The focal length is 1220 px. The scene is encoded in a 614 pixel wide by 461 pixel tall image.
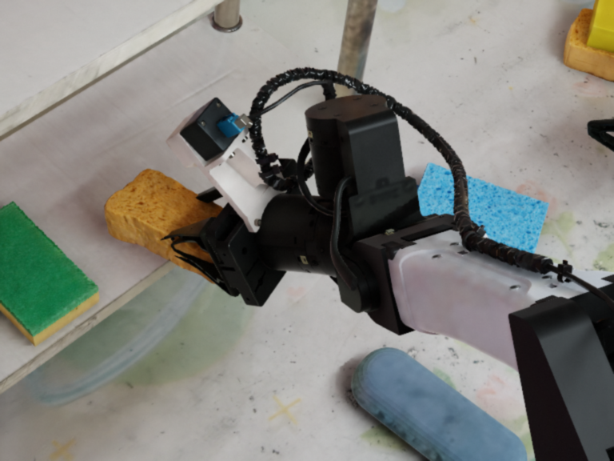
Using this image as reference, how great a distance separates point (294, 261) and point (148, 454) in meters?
0.227

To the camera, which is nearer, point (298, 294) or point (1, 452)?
point (1, 452)

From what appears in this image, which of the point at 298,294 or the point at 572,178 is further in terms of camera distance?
the point at 572,178

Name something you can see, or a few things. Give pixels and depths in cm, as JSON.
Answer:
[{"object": "green yellow cleaning sponge", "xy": [25, 299], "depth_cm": 96.2}, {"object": "blue-grey glasses case", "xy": [386, 375], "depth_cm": 100.9}, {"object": "orange cleaning sponge", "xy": [170, 205], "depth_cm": 96.4}]

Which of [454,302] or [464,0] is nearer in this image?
[454,302]

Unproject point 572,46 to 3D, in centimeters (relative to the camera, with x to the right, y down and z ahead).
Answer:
(27.6, -19.2, 126.7)

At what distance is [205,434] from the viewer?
1.004 meters

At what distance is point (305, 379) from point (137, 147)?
0.257 metres

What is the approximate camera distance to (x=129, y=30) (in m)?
0.785

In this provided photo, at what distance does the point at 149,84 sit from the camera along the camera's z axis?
1139mm

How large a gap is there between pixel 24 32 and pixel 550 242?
572 millimetres

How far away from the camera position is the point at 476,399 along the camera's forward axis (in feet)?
3.426

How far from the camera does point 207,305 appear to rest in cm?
107.8

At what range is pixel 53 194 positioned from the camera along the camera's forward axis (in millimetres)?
1054

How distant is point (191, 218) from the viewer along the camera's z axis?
3.140 feet

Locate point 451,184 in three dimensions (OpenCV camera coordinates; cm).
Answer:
(13.6, -4.3, 114.5)

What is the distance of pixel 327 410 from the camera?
1026 mm

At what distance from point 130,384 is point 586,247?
44.6 centimetres
